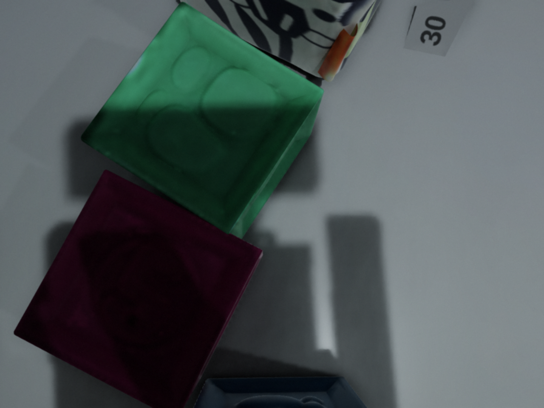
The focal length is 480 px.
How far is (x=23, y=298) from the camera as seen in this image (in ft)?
0.630

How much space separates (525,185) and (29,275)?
20.7cm

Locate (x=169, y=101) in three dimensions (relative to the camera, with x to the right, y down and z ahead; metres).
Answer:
(-0.032, -0.032, 0.151)

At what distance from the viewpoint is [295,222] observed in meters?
0.197

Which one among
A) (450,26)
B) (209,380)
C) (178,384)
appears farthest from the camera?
(450,26)

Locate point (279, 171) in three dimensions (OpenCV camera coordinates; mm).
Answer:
(3, -13, 195)

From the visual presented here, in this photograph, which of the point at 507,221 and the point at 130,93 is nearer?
the point at 130,93

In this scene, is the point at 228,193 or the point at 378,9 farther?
the point at 378,9

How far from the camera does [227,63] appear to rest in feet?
0.503

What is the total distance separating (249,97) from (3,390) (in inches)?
5.87

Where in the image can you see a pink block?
(184, 279)

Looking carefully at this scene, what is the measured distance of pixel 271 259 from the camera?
0.641ft

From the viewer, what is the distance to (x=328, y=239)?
19.7 cm

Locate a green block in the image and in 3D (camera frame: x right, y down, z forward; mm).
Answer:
(220,127), at (-16, -24, 149)

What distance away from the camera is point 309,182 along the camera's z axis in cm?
20.0

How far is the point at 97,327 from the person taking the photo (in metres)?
0.143

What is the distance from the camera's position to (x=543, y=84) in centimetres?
20.7

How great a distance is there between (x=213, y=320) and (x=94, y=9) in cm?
14.9
